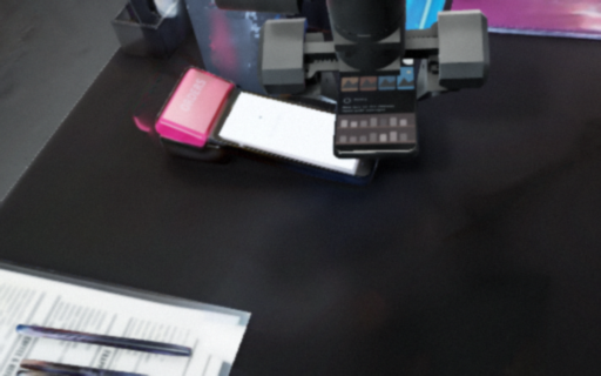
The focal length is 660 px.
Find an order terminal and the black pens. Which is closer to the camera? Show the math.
Order terminal: at (274, 127), depth ≈ 67.7 cm
Black pens: at (48, 333), depth ≈ 58.1 cm
Comparison: 58.1 < 67.7
Closer: black pens
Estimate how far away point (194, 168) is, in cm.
69.9
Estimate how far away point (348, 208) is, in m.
0.64
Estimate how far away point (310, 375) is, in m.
0.54
